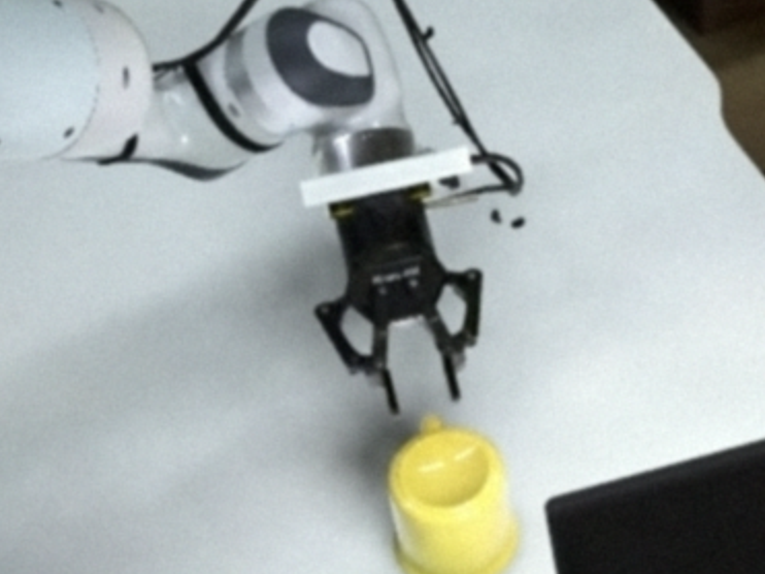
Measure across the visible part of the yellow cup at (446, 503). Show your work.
Real size ≈ 8.6 cm
Endpoints: (391, 507), (509, 499)
Apparent size = √((509 - 391)² + (507 - 499)²) = 118 px
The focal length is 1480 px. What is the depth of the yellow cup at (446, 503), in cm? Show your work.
Distance from the camera = focal length × real size / apparent size = 1480 × 8.6 / 118 = 107.9 cm
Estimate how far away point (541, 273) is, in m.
1.340
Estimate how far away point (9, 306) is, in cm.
134.6
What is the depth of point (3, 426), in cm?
124.4
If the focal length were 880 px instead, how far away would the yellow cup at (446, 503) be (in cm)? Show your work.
Distance from the camera = focal length × real size / apparent size = 880 × 8.6 / 118 = 64.1 cm
